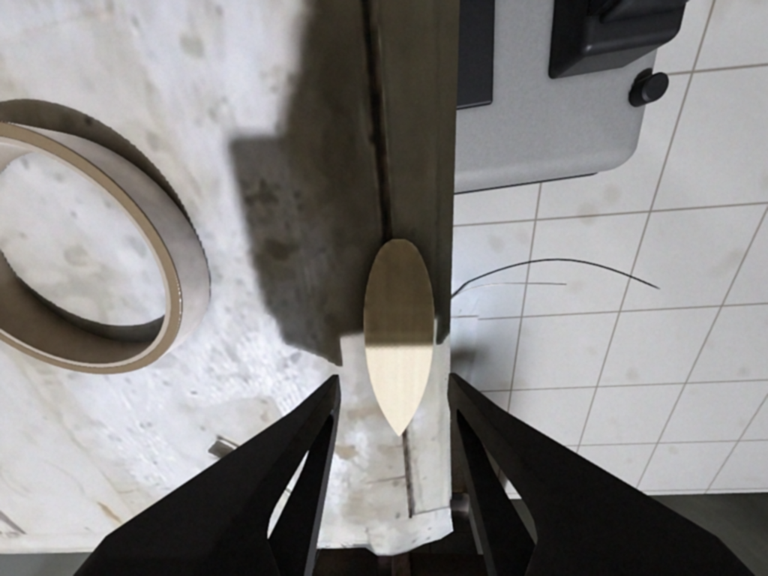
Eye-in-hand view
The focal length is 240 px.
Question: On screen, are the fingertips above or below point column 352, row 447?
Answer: Above

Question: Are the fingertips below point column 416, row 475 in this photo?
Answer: No

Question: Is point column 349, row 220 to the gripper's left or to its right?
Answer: Left

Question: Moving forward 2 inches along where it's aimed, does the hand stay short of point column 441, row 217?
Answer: No

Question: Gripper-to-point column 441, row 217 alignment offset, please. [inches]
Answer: 1 inch to the right, 3 inches up

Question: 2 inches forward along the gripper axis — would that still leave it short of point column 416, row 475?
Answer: No

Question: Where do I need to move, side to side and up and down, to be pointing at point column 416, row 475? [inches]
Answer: 1 inch to the right, 4 inches down

